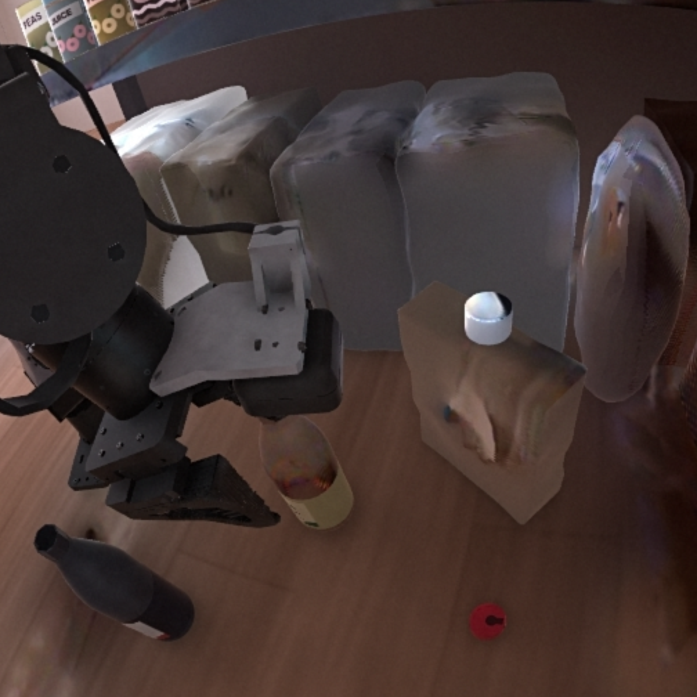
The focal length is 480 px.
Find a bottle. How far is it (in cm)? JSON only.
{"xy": [302, 472], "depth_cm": 37.8}
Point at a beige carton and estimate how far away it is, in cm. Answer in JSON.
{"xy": [481, 415], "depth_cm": 37.0}
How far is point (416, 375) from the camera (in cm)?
42.8
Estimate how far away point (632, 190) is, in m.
0.319
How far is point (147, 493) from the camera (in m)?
0.186
